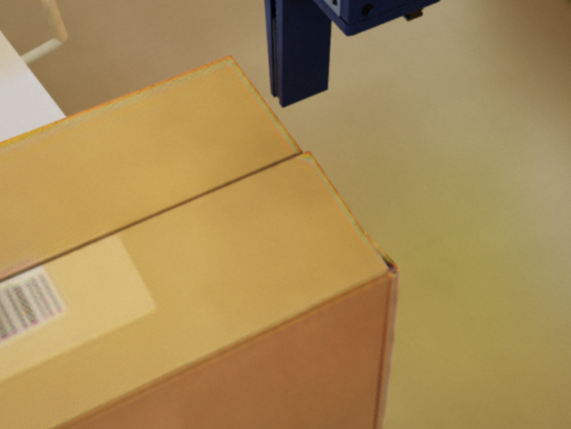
[INFO] camera depth of the spot at (x=53, y=58): 7 feet
[INFO] camera depth of the spot at (x=225, y=38): 8 feet
[INFO] camera depth of the spot at (x=184, y=58): 7 feet
[INFO] camera depth of the spot at (x=60, y=88): 7 feet
[INFO] straight-line distance the spot at (x=60, y=88) to the spot at (x=376, y=315): 6 feet
[INFO] the spot at (x=59, y=299)–the spot at (x=225, y=38) distance: 6 feet
[INFO] d(the spot at (x=184, y=58), the spot at (x=318, y=49)): 6 feet
